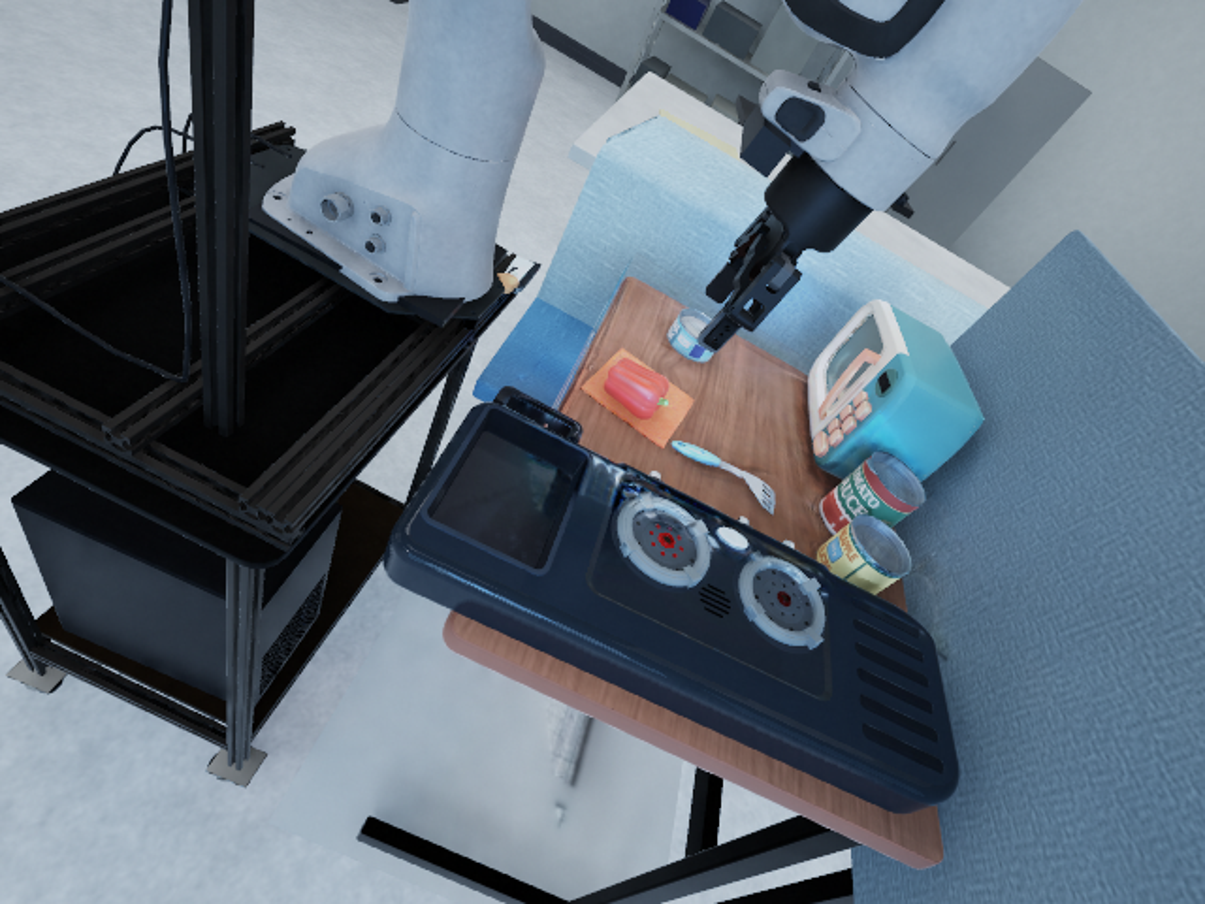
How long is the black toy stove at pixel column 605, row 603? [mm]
Around 458 millimeters.
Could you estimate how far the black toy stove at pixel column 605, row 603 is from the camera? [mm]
Around 435 millimeters.
